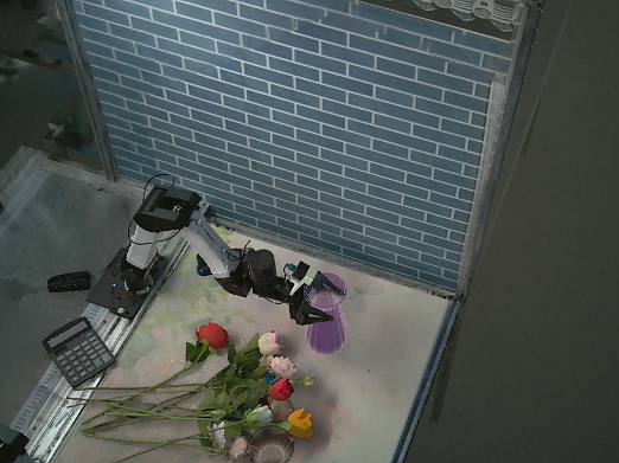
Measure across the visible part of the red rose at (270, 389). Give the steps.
True size ≈ 10.0 cm
Opposite edges: (249, 395), (291, 385)
Size in pixels = √((291 - 249)² + (395 - 385)²) = 43 px
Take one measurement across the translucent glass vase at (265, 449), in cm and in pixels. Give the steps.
True size ≈ 9.6 cm
Opposite edges: (246, 449), (293, 449)
Size in pixels = 293 - 246 = 47 px
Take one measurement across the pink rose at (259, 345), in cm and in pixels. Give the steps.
True size ≈ 13.6 cm
Opposite edges: (227, 354), (282, 340)
Size in pixels = √((282 - 227)² + (354 - 340)²) = 57 px
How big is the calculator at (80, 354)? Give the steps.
True size ≈ 15.0 cm
Opposite edges: (61, 326), (95, 375)
Size in pixels = √((95 - 61)² + (375 - 326)²) = 60 px
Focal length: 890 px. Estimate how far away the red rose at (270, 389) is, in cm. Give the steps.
Depth = focal length · true size / size in pixels = 890 · 10.0 / 43 = 207.0 cm
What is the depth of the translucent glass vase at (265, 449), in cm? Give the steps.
Depth = focal length · true size / size in pixels = 890 · 9.6 / 47 = 181.8 cm
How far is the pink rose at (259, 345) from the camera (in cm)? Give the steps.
Depth = focal length · true size / size in pixels = 890 · 13.6 / 57 = 212.4 cm
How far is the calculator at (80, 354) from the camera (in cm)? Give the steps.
Depth = focal length · true size / size in pixels = 890 · 15.0 / 60 = 222.5 cm
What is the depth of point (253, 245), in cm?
241.1
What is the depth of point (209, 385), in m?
2.129
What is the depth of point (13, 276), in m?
2.309
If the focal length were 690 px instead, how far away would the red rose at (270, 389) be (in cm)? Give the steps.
Depth = focal length · true size / size in pixels = 690 · 10.0 / 43 = 160.5 cm
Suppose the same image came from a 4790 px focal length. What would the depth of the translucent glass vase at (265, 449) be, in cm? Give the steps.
Depth = focal length · true size / size in pixels = 4790 · 9.6 / 47 = 978.4 cm
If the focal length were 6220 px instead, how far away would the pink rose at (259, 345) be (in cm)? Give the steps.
Depth = focal length · true size / size in pixels = 6220 · 13.6 / 57 = 1484.1 cm
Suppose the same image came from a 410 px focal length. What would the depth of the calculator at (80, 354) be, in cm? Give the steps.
Depth = focal length · true size / size in pixels = 410 · 15.0 / 60 = 102.5 cm
